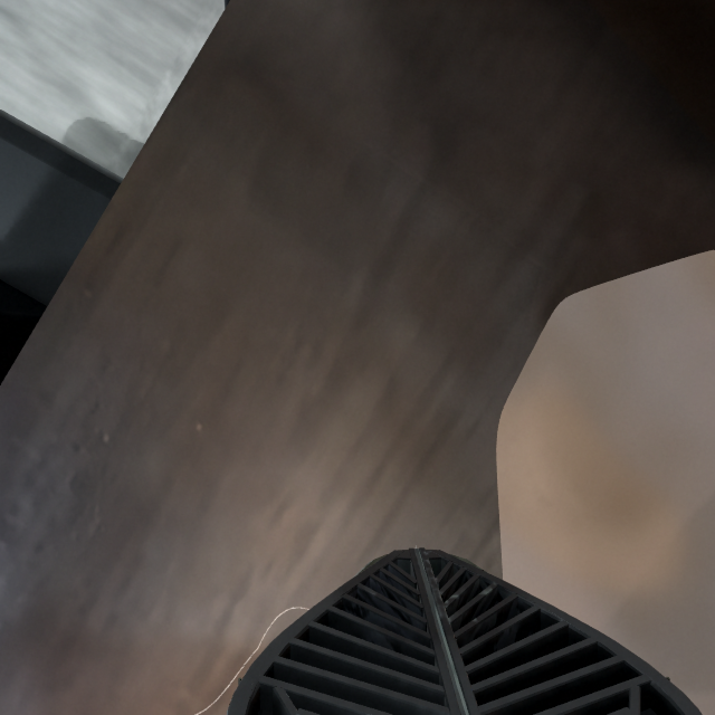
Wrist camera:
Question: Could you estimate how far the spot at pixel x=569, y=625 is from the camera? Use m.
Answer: 0.063 m

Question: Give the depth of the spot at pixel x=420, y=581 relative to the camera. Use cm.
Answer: 7.4 cm

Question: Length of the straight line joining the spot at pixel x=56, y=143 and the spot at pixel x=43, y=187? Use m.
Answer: 0.077 m

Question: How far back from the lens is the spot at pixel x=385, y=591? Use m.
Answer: 0.073 m

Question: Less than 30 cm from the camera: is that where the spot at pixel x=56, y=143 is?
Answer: no

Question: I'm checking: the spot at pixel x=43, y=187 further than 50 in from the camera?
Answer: no

